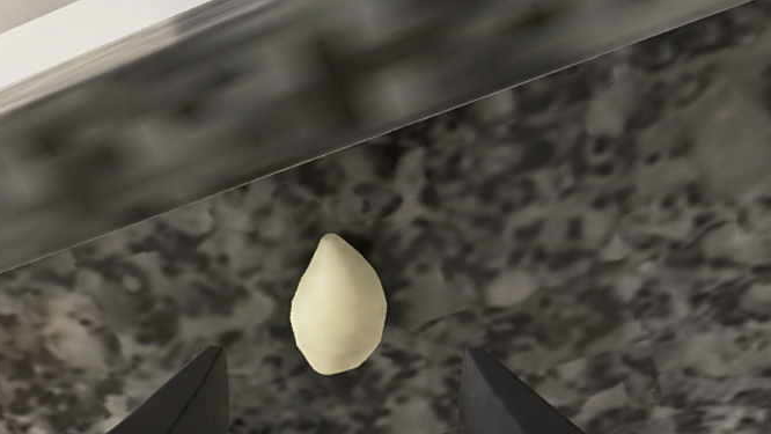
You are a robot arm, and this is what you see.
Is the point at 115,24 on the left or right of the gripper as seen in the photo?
Left, no doubt.
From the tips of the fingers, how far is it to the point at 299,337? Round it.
Close to 2 centimetres.
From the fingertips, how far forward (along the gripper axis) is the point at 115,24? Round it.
Roughly 28 centimetres.
